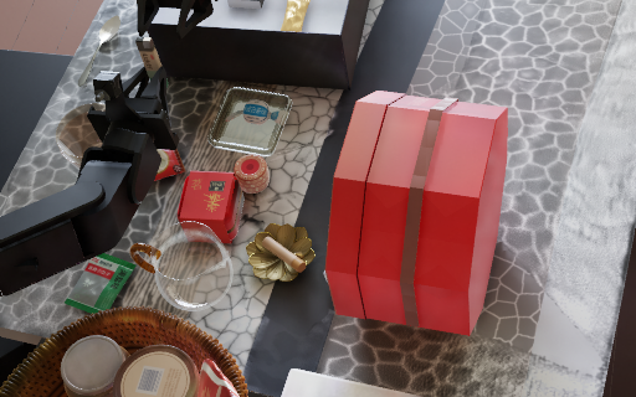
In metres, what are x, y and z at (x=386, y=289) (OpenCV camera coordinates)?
(0.077, 0.103, 1.331)

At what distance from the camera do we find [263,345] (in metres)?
1.487

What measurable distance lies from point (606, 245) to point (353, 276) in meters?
0.375

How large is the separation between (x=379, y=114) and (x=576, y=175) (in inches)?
14.16

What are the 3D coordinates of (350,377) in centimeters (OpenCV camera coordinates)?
(4.0, 21.9, 144.8)

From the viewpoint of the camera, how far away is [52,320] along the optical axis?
1546 mm

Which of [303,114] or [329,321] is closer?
[329,321]

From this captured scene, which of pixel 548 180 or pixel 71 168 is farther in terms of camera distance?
pixel 71 168

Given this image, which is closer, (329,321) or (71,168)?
(329,321)

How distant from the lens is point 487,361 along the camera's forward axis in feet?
4.713

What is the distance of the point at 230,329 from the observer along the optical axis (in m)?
1.506

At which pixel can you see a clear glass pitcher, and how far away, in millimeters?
[208,277], 1468 millimeters

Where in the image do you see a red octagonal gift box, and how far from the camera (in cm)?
[355, 282], 133.2 cm

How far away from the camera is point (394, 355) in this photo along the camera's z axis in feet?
4.779

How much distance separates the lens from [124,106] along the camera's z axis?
4.626 feet

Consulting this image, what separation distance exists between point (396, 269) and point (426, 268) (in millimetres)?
33

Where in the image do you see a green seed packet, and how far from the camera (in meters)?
(98,285), 1.560 meters

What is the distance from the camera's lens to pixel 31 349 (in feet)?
5.811

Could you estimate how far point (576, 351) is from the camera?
1.429m

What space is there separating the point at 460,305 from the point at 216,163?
47.9 cm
